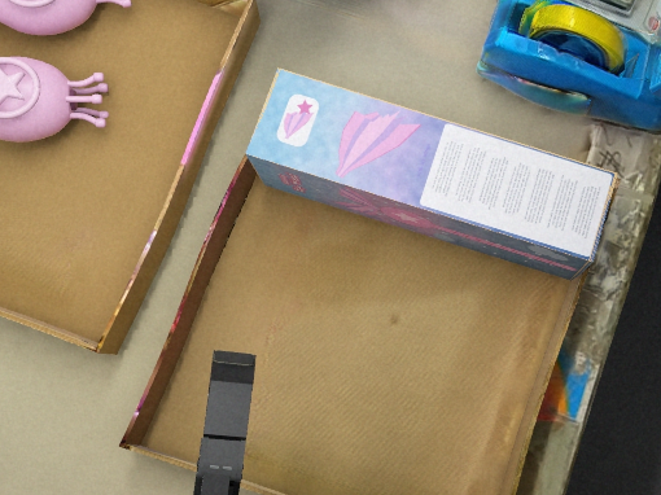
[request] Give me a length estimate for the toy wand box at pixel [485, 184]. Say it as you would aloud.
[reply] Three hundred eighteen millimetres.
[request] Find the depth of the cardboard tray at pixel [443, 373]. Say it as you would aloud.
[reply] Eight hundred sixty-five millimetres.
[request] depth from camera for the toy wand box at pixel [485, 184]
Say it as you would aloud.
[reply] Eight hundred two millimetres.
